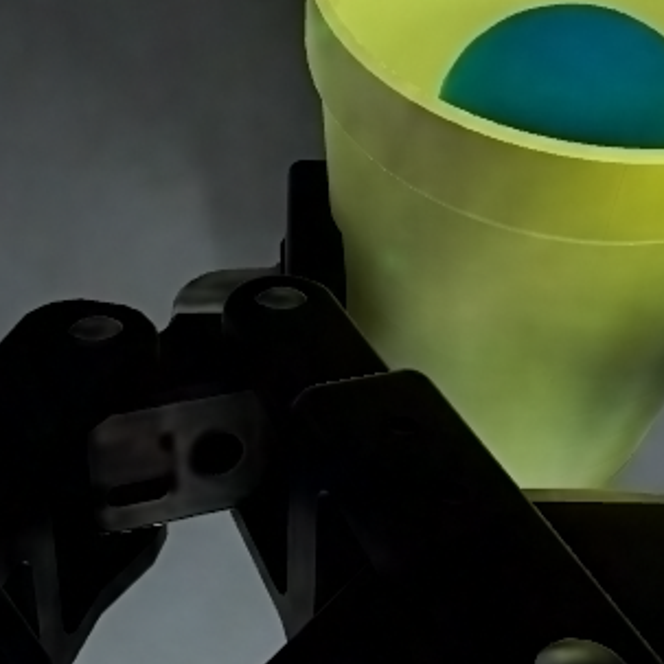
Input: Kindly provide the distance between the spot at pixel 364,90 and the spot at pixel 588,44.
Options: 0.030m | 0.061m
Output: 0.030m
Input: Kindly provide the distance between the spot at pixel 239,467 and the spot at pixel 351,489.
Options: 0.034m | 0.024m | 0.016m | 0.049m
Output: 0.034m
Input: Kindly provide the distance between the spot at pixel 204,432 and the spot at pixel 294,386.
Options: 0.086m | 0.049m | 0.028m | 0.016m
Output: 0.016m
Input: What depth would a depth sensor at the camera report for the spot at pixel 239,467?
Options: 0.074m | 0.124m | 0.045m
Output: 0.124m
